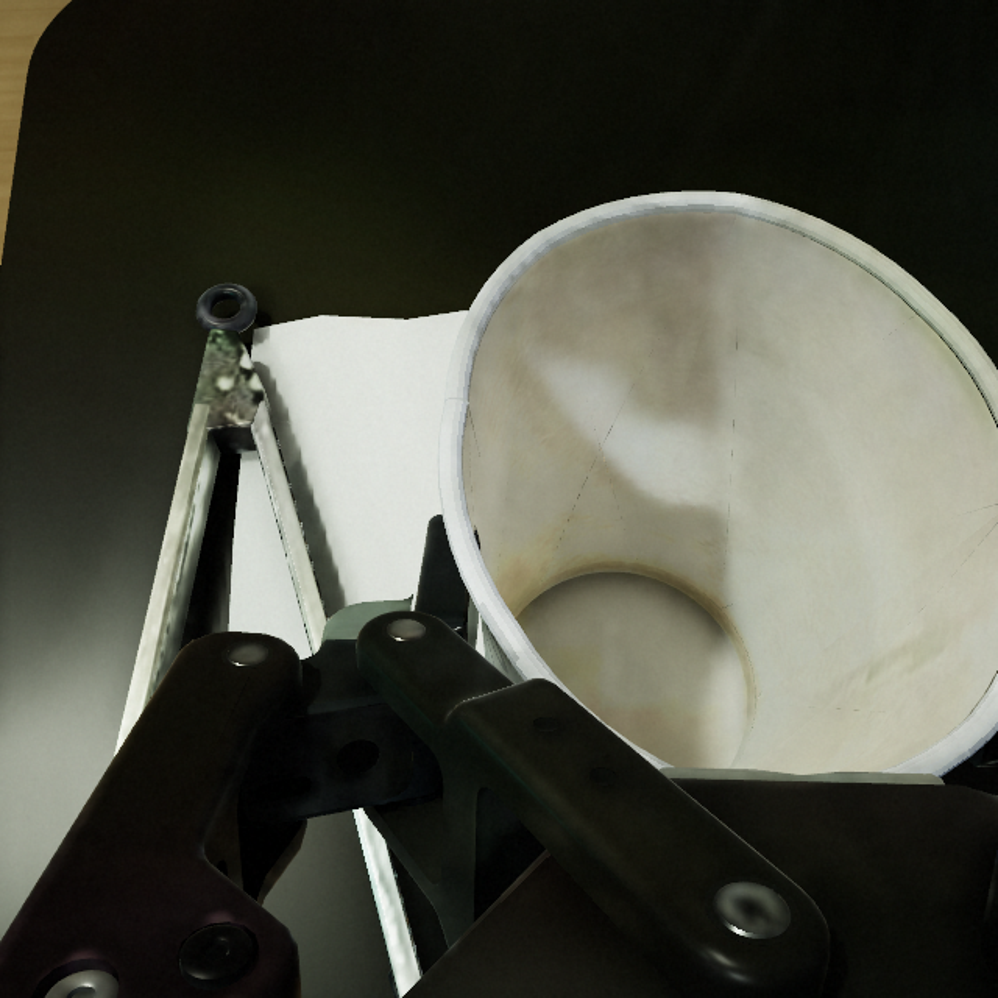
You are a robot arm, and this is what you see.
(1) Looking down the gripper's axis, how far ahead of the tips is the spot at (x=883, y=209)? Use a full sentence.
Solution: The fingertips would draw even with the spot at (x=883, y=209) after a forward move of 0.262 m.
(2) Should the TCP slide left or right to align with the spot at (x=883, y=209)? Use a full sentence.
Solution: Relative to the gripper, the spot at (x=883, y=209) is on the right.
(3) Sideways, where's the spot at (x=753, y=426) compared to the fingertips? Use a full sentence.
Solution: I need to move sideways to line up with the spot at (x=753, y=426), and the move is 0.018 m right.
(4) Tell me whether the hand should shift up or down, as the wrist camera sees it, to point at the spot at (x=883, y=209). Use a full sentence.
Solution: As shown by the wrist cam, the gripper reaches the spot at (x=883, y=209) in aim by moving up.
